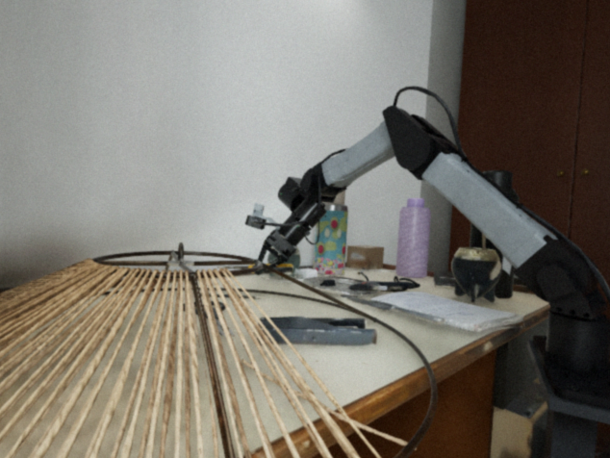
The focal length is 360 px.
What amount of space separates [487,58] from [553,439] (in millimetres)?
1736

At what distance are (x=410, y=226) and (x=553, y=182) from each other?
2.774 feet

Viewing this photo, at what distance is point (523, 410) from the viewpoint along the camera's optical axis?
2.624 ft

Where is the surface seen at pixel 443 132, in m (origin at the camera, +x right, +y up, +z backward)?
(0.673, 0.471, -1.741)

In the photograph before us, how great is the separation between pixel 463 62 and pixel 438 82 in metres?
0.230

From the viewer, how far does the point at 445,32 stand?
5.569 feet

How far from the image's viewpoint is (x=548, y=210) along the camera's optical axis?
149.9cm

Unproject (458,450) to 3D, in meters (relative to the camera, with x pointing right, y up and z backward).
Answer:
(0.295, -0.426, -0.688)

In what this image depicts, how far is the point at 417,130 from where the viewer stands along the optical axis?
560mm

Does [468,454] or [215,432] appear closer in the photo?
[215,432]

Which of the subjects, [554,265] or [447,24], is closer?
[554,265]

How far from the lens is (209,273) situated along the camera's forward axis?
372 millimetres

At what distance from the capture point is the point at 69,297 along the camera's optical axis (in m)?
0.320

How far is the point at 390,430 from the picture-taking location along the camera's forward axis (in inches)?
31.48

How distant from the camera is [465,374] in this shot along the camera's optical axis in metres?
0.681

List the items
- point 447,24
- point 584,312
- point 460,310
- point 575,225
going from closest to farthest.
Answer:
point 584,312, point 460,310, point 575,225, point 447,24

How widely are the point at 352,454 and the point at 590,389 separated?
0.960 ft

